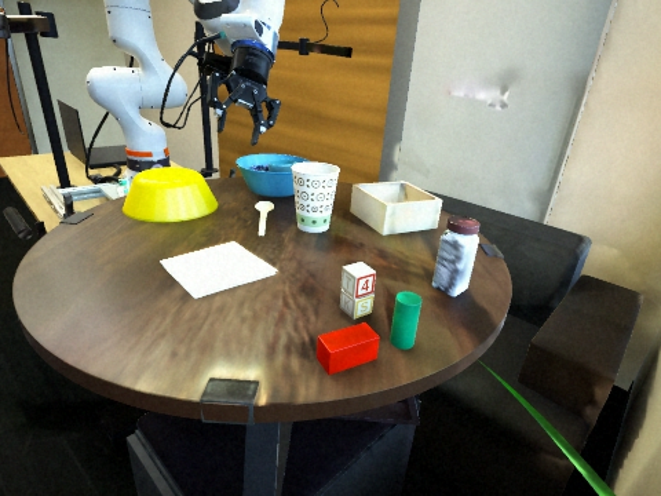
What's the spatial distance between the wooden box located at (369,205) and the laptop located at (73,121)?
[1] 312.5 centimetres
[2] 150.3 centimetres
Answer:
[2]
What's the distance to the white napkin located at (203,280) from the camera position?
[1] 94.0 centimetres
[2] 161.1 centimetres
[3] 54.9 centimetres
Answer:
[3]
Need depth of the laptop located at (73,121) from the camera.
[1] 166.9 centimetres
[2] 116.7 centimetres
[3] 57.1 centimetres
[4] 81.7 centimetres
Answer:
[1]
